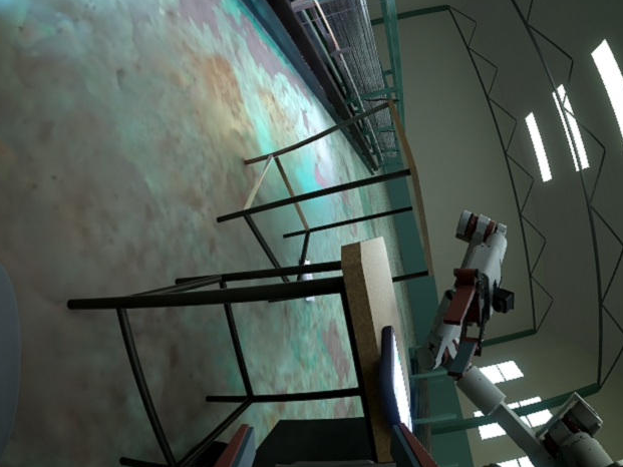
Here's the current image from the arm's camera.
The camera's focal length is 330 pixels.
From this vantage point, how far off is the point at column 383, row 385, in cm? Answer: 22.5
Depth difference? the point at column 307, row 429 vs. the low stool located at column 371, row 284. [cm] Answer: 18.2
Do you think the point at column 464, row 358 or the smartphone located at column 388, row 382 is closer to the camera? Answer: smartphone located at column 388, row 382
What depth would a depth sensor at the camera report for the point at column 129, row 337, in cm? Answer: 35.8
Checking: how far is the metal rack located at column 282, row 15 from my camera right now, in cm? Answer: 157.6
